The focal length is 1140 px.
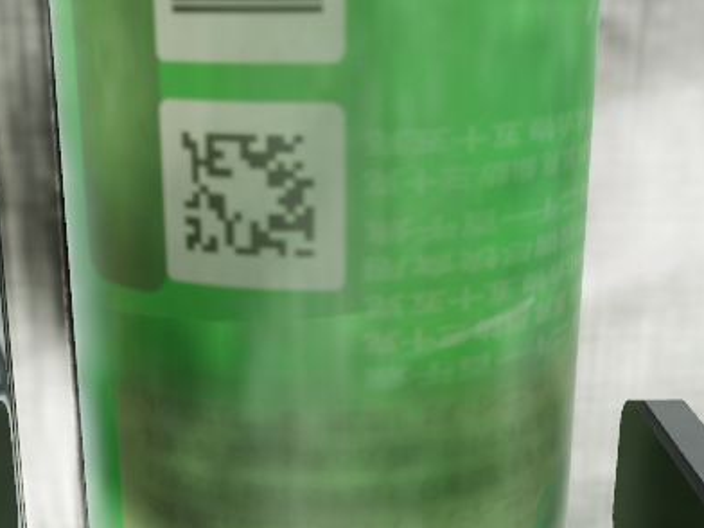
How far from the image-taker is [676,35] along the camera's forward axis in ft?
0.582

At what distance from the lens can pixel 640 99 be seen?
0.589 feet

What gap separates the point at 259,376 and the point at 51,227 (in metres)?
0.061

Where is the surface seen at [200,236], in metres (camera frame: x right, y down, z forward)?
(-0.016, -0.003, 0.118)

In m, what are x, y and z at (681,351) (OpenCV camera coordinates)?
(0.054, 0.015, 0.190)

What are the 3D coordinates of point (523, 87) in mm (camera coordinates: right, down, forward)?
(18, -18, 120)

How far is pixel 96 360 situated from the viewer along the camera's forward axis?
0.134 meters

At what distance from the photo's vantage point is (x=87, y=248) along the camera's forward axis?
0.131 m

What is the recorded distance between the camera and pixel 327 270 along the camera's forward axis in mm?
117

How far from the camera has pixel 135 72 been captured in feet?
0.385

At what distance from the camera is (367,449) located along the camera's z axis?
0.122 meters

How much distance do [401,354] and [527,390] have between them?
19mm

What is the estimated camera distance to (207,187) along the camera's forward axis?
11.7cm

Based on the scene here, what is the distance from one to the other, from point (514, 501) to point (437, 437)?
0.016 m

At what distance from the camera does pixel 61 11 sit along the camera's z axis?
0.126m
